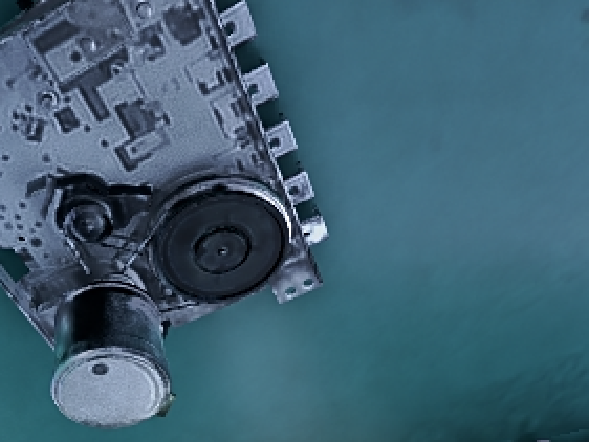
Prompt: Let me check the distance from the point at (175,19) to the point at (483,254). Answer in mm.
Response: 136 millimeters.

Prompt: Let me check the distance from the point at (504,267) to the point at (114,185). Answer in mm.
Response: 140 millimeters.

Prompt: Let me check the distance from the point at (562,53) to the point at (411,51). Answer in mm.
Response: 41 millimeters.

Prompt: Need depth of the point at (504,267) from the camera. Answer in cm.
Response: 22.6 centimeters.

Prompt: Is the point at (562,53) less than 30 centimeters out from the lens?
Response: Yes.

